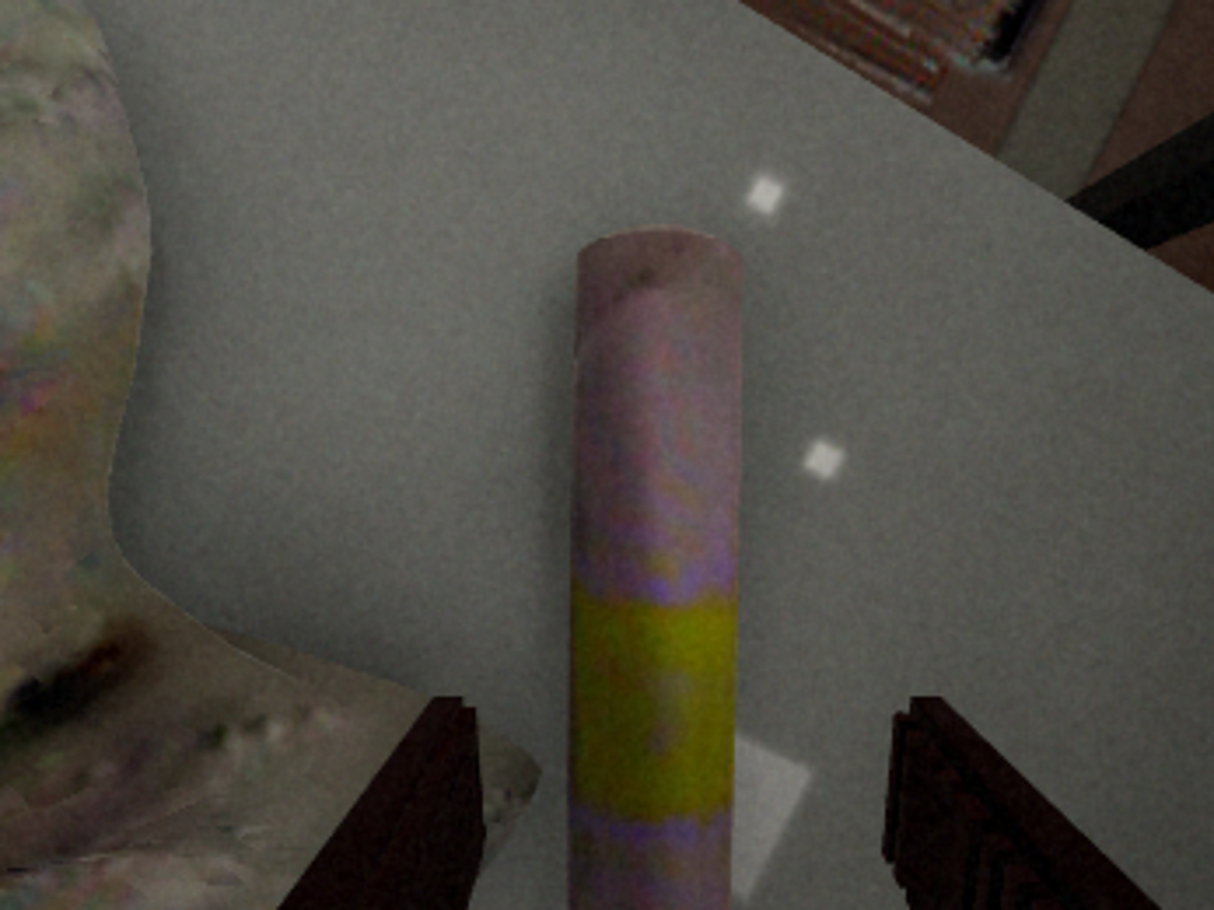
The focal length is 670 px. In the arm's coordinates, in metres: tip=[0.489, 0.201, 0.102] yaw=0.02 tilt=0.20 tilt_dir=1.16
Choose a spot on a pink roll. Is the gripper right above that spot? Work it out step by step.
Pink roll: at (631, 901)
Spot straight below the gripper: (662, 712)
Offset right in the image ≈ -0.005 m
Offset up in the image ≈ -0.032 m
Image right, in the arm's axes = (cos(yaw), sin(yaw)) = (cos(0.02), sin(0.02)) = (1.000, 0.020)
Image up, in the arm's axes = (-sin(yaw), cos(yaw)) = (-0.020, 1.000)
Move = offset right × image right + offset up × image up = -0.005 × (1.000, 0.020) + (-0.032) × (-0.020, 1.000) = (-0.004, -0.032) m
New position = tip + move = (0.489, 0.201) + (-0.004, -0.032) = (0.485, 0.169) m
Distance to move = √((-0.004)² + (-0.032)²) = 0.032 m
Lined up (within 0.02 m)? 0.032 ≥ 0.02, so no
